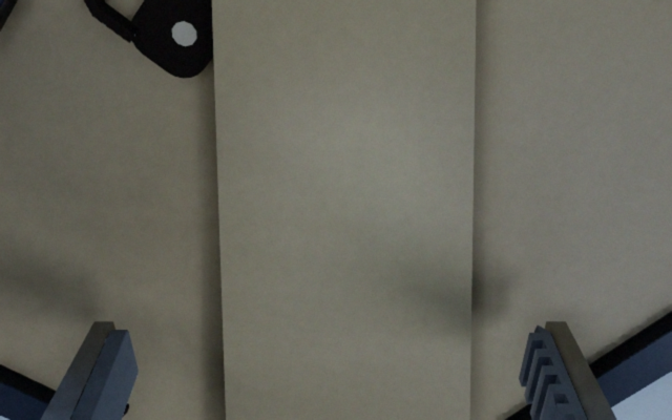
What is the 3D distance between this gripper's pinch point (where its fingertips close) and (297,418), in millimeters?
25

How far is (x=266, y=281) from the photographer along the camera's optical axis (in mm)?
111

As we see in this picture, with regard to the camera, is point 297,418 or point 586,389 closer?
point 586,389

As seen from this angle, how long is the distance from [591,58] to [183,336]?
93 mm

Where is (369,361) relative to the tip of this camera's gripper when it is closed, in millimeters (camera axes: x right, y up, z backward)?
(8, -4, -7)

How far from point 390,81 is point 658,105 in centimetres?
4.5

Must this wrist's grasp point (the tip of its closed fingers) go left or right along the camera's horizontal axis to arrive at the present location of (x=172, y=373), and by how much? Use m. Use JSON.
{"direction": "left", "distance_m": 0.034}

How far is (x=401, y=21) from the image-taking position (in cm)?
8.8

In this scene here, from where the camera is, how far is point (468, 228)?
0.346 feet

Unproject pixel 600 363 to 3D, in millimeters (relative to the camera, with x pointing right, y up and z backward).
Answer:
(56, -33, -129)

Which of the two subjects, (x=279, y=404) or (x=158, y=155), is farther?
(x=279, y=404)

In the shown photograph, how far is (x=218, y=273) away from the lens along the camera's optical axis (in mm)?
117

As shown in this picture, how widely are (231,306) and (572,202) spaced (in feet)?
0.214

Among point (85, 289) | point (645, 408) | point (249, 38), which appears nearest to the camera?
point (249, 38)

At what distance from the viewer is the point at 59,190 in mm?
107

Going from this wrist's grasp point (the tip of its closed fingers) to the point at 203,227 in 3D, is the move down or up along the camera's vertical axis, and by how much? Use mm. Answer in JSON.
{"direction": "up", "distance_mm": 23}

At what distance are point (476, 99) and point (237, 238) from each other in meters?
0.047

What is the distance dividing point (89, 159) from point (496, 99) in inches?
2.70

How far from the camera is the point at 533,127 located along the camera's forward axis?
10.0 cm

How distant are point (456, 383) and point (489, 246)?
3.1 cm

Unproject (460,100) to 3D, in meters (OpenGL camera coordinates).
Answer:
(0.019, 0.017, -0.094)

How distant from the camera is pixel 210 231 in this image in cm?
11.1

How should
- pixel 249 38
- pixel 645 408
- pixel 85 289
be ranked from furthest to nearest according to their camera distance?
pixel 645 408 → pixel 85 289 → pixel 249 38

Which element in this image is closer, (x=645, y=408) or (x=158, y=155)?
(x=158, y=155)

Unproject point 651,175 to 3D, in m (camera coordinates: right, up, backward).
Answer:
(0.055, 0.006, -0.105)

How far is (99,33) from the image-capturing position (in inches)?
3.61

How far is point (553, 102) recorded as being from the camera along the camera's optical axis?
98 millimetres
